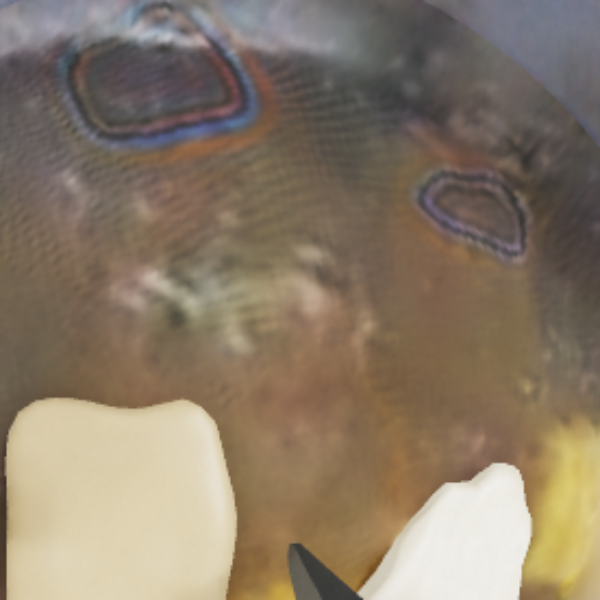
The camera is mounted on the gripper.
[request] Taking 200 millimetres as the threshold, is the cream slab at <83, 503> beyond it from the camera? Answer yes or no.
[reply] no
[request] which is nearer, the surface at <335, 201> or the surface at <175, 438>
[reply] the surface at <175, 438>
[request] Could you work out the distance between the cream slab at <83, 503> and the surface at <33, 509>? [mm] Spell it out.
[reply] eleven millimetres
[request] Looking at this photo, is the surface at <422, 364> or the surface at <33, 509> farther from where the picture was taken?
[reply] the surface at <422, 364>
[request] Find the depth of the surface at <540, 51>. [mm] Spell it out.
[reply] one hundred thirty-two millimetres
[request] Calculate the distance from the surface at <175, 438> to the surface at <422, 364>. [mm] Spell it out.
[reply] sixty-two millimetres
